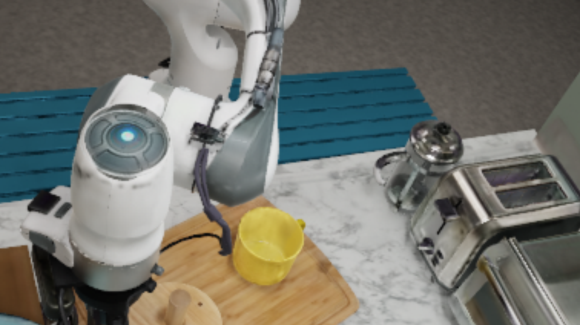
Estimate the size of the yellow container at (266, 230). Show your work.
Real size ≈ 13.0 cm
Opposite edges: (248, 281), (282, 210)
Apparent size = √((282 - 248)² + (281 - 210)²) = 79 px
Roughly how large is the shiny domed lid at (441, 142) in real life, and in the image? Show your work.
Real size ≈ 9.3 cm
Opposite edges: (409, 142), (461, 142)
Apparent size = 461 - 409 = 52 px
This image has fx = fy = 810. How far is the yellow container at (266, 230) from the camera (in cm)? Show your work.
Depth = focal length × real size / apparent size = 810 × 13.0 / 79 = 133.3 cm
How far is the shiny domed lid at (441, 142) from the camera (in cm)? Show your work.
Depth = focal length × real size / apparent size = 810 × 9.3 / 52 = 144.9 cm
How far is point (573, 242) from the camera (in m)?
1.301
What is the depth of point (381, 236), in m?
1.497
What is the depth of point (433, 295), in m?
1.444
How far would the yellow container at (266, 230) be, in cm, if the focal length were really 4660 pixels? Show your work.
Depth = focal length × real size / apparent size = 4660 × 13.0 / 79 = 766.8 cm
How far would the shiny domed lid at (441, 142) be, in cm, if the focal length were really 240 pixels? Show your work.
Depth = focal length × real size / apparent size = 240 × 9.3 / 52 = 42.9 cm
